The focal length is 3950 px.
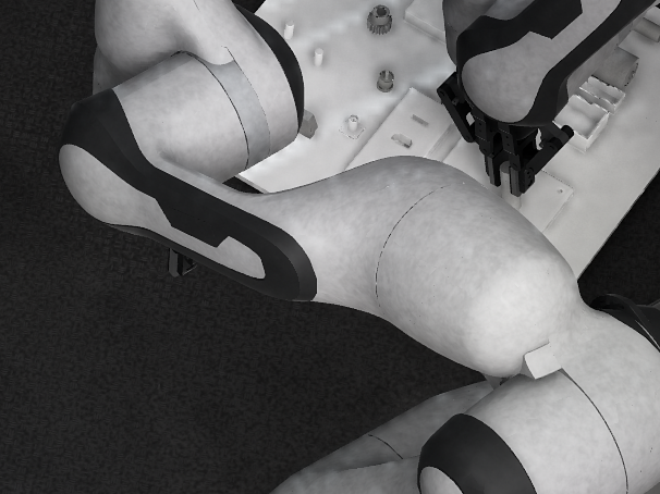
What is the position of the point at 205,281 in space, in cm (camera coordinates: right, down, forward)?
(-10.7, 3.0, 339.6)

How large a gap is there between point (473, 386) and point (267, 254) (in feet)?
1.067

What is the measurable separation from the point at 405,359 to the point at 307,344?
85 millimetres

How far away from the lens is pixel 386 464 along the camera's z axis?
2.789 m

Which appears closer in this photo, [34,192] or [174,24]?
[174,24]

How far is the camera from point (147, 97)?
8.994ft

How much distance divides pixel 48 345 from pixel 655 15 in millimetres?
661

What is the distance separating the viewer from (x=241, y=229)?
263.9cm

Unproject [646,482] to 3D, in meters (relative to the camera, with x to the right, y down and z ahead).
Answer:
(0.205, 0.153, 2.562)

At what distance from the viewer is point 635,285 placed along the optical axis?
11.281 feet

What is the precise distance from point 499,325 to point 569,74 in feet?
1.911

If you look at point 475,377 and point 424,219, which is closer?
point 424,219

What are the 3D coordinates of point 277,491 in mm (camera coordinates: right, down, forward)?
(-38, 176, 2842)

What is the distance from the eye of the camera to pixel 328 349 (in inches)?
132.65

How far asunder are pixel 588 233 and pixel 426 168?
85.7 cm

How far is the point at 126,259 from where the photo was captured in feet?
11.157

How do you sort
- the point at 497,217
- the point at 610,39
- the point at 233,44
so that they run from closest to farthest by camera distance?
the point at 497,217 → the point at 233,44 → the point at 610,39

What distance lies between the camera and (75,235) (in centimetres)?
340.9

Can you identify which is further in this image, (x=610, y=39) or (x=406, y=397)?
(x=406, y=397)

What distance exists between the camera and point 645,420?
8.340 feet

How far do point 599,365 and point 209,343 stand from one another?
85.8 centimetres

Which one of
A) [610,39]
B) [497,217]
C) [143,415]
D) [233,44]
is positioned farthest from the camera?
[143,415]

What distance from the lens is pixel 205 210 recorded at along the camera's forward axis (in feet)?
8.728
